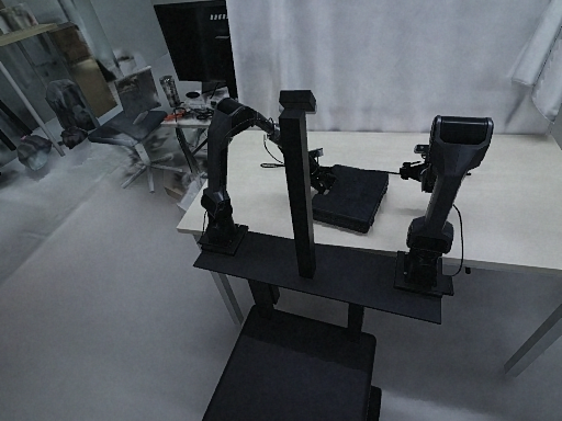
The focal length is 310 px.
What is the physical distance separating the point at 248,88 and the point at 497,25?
97.7 cm

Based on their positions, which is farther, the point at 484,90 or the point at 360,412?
the point at 484,90

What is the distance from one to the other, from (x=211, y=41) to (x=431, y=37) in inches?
40.09

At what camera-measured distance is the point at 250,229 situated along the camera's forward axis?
3.603 ft

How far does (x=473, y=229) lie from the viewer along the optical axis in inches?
38.57

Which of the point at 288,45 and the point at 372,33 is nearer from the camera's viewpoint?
the point at 372,33

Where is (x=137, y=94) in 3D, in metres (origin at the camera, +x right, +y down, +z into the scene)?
(-0.991, -0.801, 2.174)

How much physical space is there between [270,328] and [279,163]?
677mm

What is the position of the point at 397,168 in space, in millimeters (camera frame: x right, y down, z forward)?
(464, -168, 1246)

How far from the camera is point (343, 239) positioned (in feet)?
3.33

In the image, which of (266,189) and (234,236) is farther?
(266,189)

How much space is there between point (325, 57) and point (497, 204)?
84.8cm

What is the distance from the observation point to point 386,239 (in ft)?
3.26

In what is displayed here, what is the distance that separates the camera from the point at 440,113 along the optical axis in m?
1.33

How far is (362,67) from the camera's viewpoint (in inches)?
50.35

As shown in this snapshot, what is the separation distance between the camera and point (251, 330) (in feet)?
3.47

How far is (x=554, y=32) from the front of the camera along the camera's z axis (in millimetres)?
1027

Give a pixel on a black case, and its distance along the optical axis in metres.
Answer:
(349, 200), 1.060 metres
